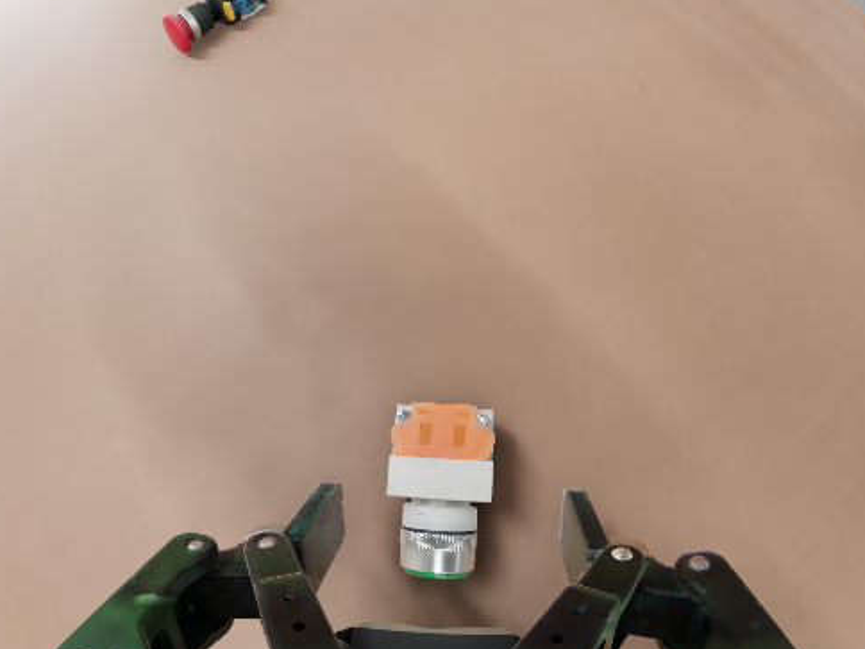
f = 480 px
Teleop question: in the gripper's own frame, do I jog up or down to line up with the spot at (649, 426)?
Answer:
up
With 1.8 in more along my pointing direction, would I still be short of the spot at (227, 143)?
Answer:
yep
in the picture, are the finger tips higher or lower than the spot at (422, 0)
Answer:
lower
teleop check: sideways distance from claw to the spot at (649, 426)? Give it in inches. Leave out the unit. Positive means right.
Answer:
3.2
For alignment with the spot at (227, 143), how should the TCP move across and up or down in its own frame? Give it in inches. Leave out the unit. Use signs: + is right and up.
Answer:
-5.5, 6.2
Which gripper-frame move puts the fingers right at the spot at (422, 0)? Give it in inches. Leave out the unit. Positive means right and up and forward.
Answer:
-1.2, 10.9, 6.9
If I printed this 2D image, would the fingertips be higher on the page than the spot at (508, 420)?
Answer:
nope
